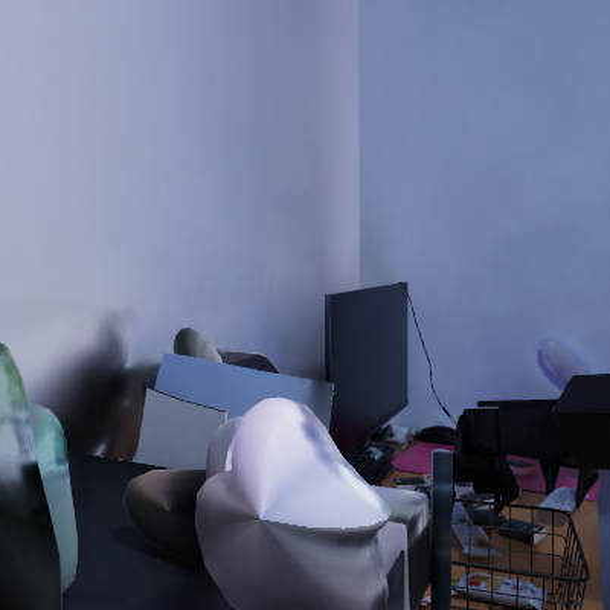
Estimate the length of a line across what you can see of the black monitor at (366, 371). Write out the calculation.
True size ≈ 32.9 cm
Edge pixels: (365, 288), (367, 438)
Size in pixels = √((367 − 365)² + (438 − 288)²) = 150 px
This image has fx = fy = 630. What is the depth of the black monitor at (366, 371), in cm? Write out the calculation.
Distance from the camera = focal length × true size ÷ size in pixels = 630 × 32.9 ÷ 150 = 138.2 cm
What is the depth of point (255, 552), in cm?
40.7
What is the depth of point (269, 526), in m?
0.400
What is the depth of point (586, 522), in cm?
118.1
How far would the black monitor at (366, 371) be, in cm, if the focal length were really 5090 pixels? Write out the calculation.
Distance from the camera = focal length × true size ÷ size in pixels = 5090 × 32.9 ÷ 150 = 1116.4 cm
